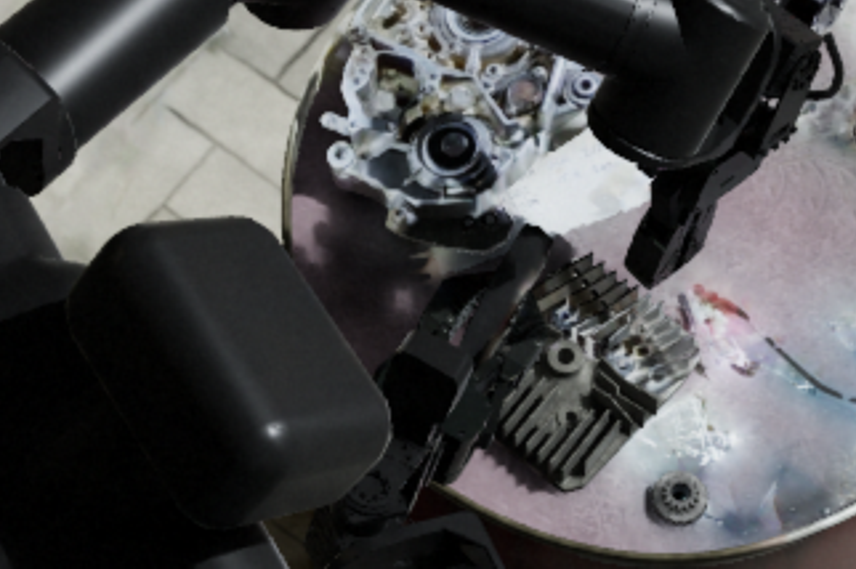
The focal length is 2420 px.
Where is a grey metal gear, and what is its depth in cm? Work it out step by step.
Position in the image: (673, 509)
Edge pixels: (651, 498), (709, 498)
Span in the image = 709 - 651 = 58 px
Actual span ≈ 4.2 cm
Distance from the camera = focal length · actual span / span in the image = 2420 · 4.2 / 58 = 175.2 cm
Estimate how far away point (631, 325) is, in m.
1.806
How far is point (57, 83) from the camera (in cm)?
135.7
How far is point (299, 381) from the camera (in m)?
1.121
